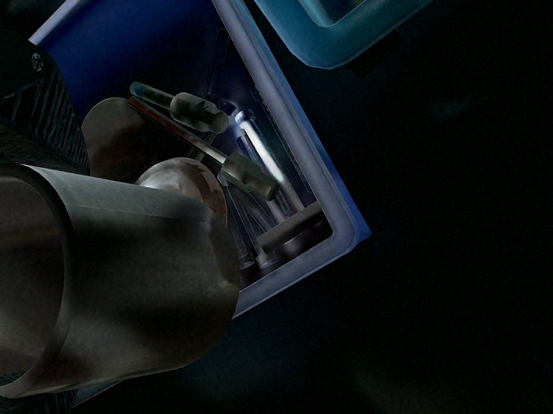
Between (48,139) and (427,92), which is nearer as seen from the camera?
(48,139)

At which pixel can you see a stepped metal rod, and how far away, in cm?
(243,168), 28.1 cm

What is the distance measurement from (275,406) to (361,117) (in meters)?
0.164

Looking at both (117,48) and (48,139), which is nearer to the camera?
(48,139)

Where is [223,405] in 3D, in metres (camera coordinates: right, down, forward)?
(-0.030, 0.115, 0.310)

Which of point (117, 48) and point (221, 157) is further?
point (117, 48)

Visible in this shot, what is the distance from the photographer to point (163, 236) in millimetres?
160

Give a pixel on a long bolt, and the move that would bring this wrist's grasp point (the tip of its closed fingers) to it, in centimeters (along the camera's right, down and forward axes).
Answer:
[277, 175], offset (7.2, -4.0, 9.7)

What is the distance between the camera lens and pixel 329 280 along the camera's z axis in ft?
0.934

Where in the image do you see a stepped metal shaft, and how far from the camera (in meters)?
[207, 115], 0.292 meters

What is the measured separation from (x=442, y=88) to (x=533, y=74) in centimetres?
4.1

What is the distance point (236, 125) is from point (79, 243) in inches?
7.51

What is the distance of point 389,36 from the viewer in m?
0.263

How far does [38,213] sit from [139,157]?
12.9 centimetres

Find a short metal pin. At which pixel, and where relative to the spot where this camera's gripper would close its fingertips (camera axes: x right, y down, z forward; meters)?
(281, 233), offset (0.074, -0.010, 0.074)

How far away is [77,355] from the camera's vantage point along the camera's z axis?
138 mm

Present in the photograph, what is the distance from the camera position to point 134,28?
1.073 ft

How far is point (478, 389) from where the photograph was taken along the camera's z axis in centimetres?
24.2

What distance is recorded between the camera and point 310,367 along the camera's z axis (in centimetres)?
28.5

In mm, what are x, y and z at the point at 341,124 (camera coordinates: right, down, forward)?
(35, -45, 291)

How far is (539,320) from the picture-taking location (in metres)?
0.233
